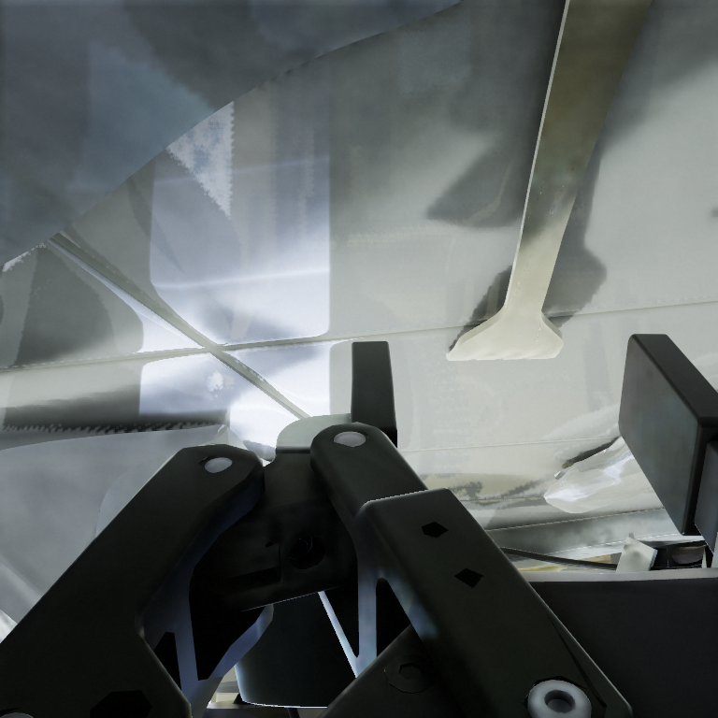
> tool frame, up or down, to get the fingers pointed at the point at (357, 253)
Up
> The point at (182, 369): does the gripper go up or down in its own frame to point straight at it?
Down
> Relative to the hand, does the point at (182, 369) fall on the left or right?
Left
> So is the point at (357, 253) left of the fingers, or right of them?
Left
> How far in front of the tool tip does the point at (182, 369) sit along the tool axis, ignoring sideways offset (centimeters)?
8 centimeters
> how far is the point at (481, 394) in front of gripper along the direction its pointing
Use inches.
4 inches
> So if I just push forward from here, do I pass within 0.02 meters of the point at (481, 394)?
No
